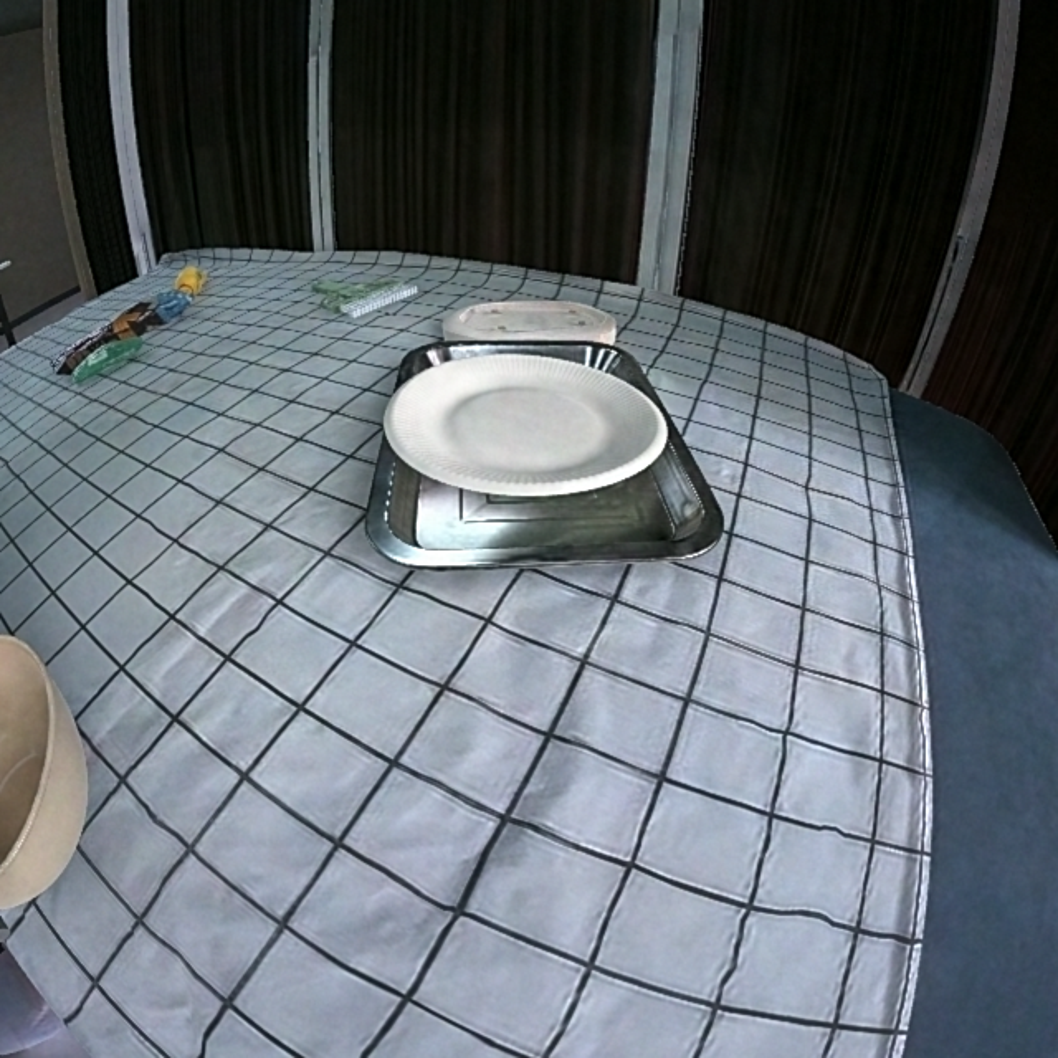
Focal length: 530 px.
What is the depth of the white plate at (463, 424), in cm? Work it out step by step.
True size: about 17.4 cm
Edge pixels: (383, 424), (666, 424)
Apparent size = 666 - 383 = 283 px
Distance from the camera = focal length * true size / apparent size = 530 * 17.4 / 283 = 32.6 cm
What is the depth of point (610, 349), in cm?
41.9
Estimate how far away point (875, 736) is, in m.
0.189
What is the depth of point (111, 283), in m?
1.012
